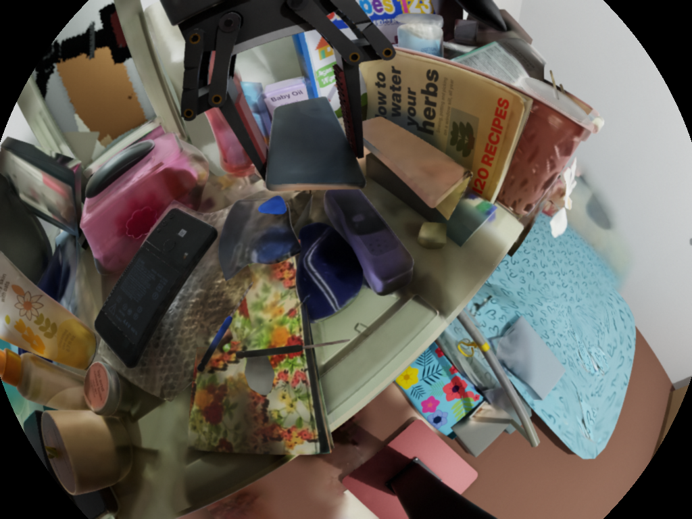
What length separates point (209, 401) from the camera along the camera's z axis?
0.141 meters

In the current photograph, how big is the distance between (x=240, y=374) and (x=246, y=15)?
221 millimetres

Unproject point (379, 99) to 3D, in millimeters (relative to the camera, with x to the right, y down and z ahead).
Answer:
(45, -216, 290)

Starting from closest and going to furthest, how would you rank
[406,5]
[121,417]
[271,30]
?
[271,30] < [121,417] < [406,5]

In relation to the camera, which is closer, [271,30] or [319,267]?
[271,30]

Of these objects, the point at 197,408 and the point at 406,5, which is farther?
the point at 406,5

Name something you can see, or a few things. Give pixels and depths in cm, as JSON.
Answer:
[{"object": "dark blue-grey slab", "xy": [309, 154], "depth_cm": 16.4}, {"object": "dark framed mirror", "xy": [65, 218], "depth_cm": 20.7}, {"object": "reddish-pink container", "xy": [522, 186], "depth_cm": 21.0}]

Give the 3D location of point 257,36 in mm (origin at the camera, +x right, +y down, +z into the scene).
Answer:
(-46, -116, 88)

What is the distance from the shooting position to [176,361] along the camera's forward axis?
15.5 cm

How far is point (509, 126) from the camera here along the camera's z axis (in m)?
0.162

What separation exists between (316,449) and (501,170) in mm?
273

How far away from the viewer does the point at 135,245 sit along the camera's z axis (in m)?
0.221

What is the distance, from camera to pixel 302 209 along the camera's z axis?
0.743 ft

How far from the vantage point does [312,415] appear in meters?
0.138

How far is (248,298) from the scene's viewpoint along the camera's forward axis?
0.603 ft

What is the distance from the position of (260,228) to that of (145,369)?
15.9 centimetres

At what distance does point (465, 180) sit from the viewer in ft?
0.711

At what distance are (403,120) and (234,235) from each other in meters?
0.244
